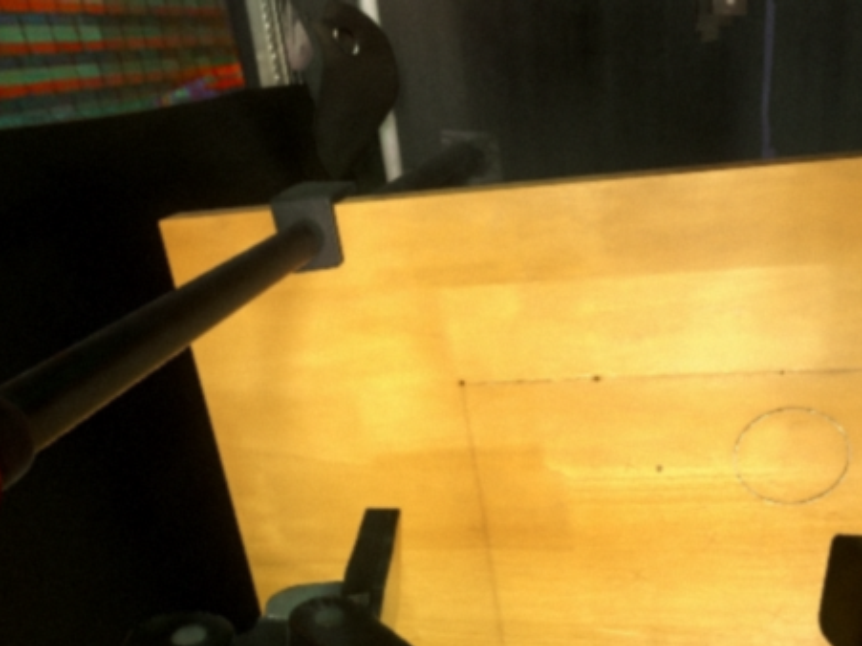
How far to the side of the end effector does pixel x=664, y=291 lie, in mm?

105 millimetres to the right

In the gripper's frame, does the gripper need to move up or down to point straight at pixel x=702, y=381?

down

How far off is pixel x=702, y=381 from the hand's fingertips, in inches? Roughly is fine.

17 inches

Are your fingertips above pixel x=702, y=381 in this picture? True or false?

false

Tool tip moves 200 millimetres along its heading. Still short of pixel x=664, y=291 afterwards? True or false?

true

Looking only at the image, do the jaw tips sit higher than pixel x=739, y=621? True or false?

true

